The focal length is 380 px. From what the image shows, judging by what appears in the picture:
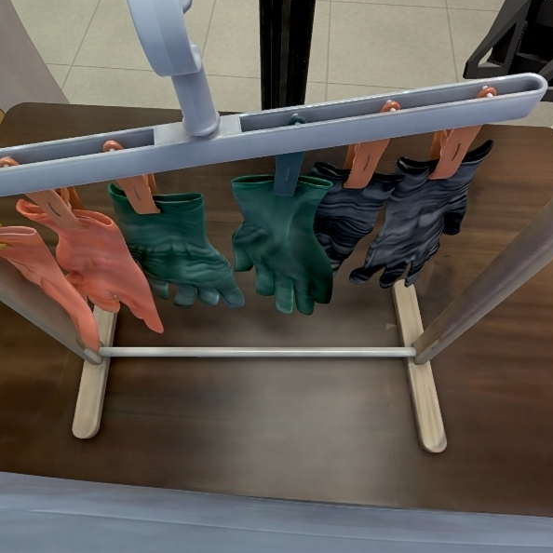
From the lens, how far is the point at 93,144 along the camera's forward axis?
8.11 inches

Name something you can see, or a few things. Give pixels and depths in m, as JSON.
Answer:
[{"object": "wooden drying rack", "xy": [507, 267], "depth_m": 0.311}, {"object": "orange glove", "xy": [96, 258], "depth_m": 0.310}, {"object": "white plastic hanger", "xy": [74, 159], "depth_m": 0.196}, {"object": "gray striped glove", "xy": [397, 241], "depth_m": 0.340}, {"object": "green glove", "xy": [279, 250], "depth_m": 0.330}]

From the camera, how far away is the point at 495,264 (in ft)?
1.073

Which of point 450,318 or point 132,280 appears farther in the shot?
point 450,318

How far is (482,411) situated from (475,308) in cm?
22.2

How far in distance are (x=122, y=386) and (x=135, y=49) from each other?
6.160 ft

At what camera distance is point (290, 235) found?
1.018ft

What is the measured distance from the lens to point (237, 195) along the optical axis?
270mm

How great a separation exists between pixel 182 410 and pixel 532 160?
69.7cm

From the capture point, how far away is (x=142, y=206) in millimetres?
254

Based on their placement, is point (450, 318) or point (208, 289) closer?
point (208, 289)

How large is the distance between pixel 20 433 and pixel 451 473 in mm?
538

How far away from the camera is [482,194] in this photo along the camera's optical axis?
0.640 m

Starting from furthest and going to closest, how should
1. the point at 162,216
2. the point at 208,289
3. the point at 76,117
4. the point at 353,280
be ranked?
the point at 76,117 → the point at 353,280 → the point at 208,289 → the point at 162,216

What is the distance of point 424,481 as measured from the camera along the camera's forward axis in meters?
0.472

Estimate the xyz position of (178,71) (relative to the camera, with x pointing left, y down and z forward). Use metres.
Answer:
(0.037, -0.078, 0.144)

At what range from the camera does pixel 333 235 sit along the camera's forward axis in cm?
35.5

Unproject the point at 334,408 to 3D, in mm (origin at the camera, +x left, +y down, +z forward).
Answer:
(-75, 171, 503)
